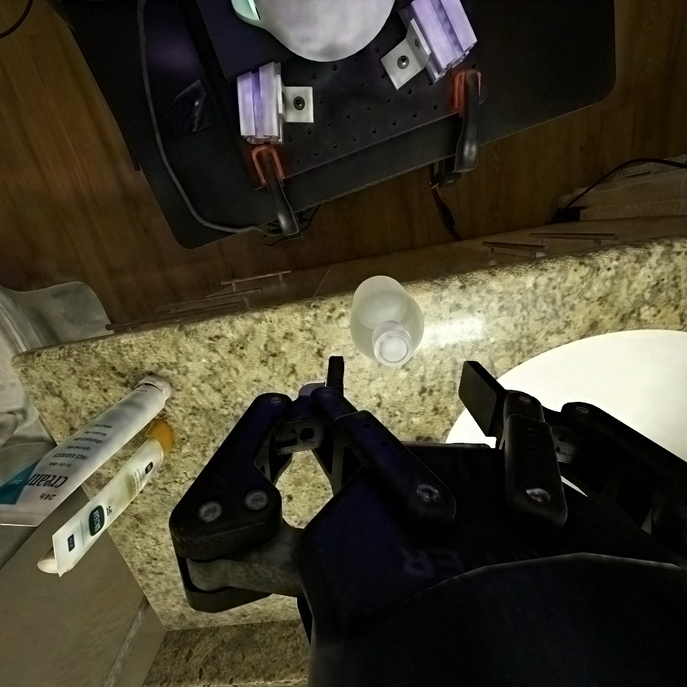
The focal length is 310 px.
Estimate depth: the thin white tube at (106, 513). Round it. The depth is 32 cm.
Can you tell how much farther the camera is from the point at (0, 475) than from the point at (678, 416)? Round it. Something like 34 cm.
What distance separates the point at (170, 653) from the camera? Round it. Depth: 53 cm.
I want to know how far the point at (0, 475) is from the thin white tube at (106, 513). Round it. About 88 cm apart.
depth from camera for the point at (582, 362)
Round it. The camera is 50 cm from the point at (582, 362).
